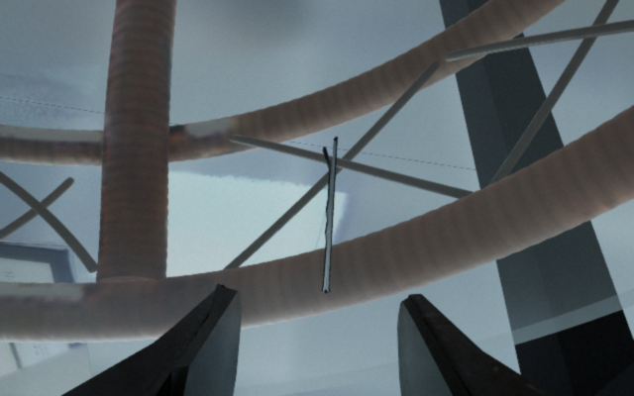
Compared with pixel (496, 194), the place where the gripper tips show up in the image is lower.
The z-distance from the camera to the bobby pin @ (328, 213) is 15.2 cm.
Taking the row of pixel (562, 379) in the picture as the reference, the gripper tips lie above it.
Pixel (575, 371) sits 30.3 cm from the camera.
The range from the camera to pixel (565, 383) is 30.2 cm.
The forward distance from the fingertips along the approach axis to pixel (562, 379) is 6.3 cm.
